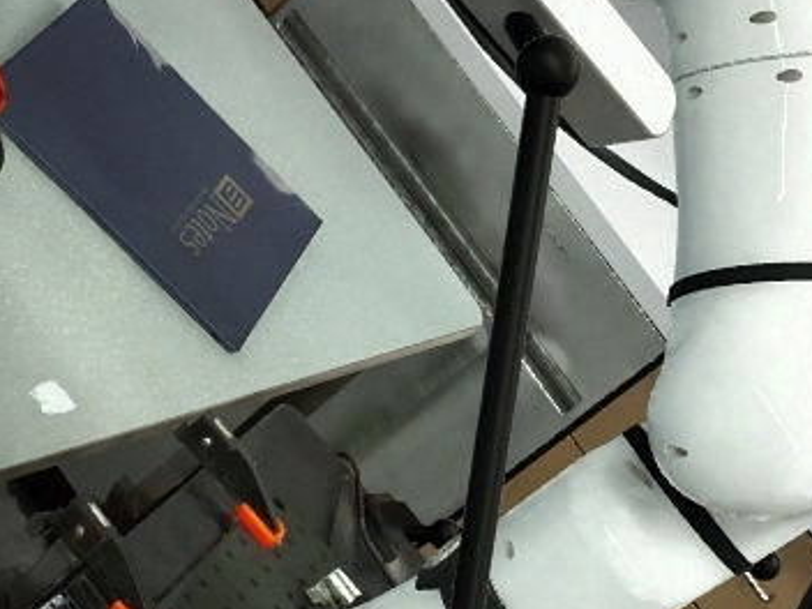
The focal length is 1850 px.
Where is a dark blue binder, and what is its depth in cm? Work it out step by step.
Position in the image: (93, 130)
Edges: (30, 41), (278, 290)
Apparent size = √((278 - 30)² + (290 - 41)²) = 351 px
Real size ≈ 29.1 cm
Depth = focal length · real size / apparent size = 1850 · 29.1 / 351 = 153.4 cm
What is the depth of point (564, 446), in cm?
211.0
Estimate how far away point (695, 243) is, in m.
1.029
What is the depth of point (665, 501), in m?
1.096
